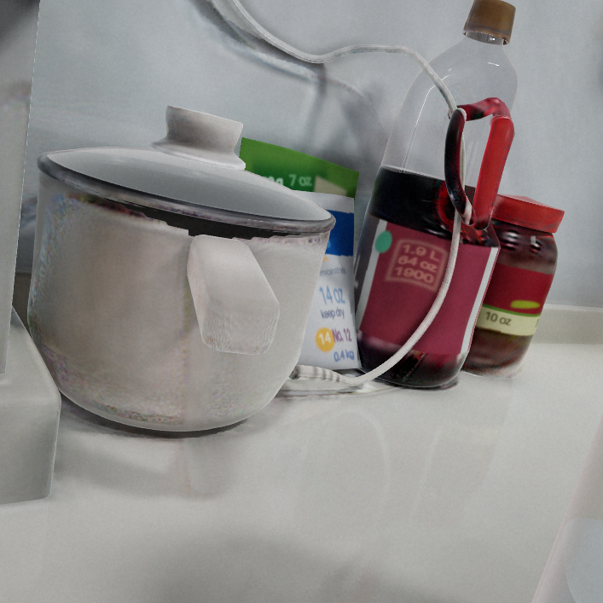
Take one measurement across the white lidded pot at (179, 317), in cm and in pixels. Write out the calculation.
Physical size ~ 14.9 cm
Opposite edges: (29, 286), (302, 343)
Size in pixels = sqrt((302 - 29)**2 + (343 - 286)**2) = 279 px
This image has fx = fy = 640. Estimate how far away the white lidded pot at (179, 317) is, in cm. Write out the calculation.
Distance = focal length * physical size / size in pixels = 640 * 14.9 / 279 = 34.2 cm
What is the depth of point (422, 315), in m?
0.494
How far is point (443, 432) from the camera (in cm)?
45.1
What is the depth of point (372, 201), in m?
0.512
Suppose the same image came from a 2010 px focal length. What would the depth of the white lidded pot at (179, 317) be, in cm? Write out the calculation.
Distance = focal length * physical size / size in pixels = 2010 * 14.9 / 279 = 107.3 cm
